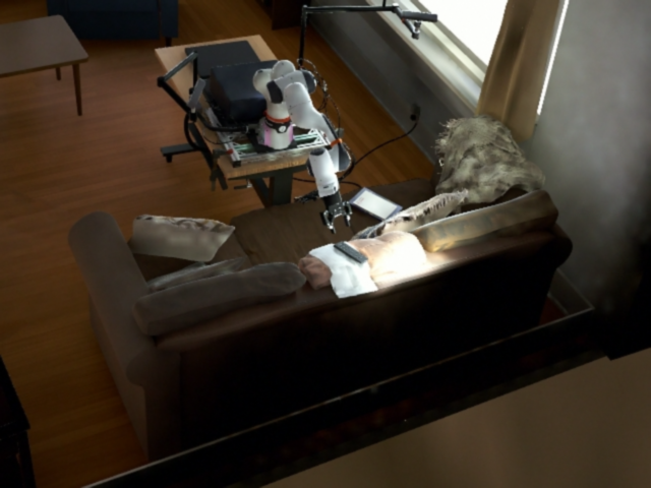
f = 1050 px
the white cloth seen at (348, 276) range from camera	427 cm
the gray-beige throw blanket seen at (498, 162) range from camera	503 cm
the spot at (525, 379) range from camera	510 cm
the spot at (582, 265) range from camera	522 cm
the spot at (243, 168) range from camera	494 cm
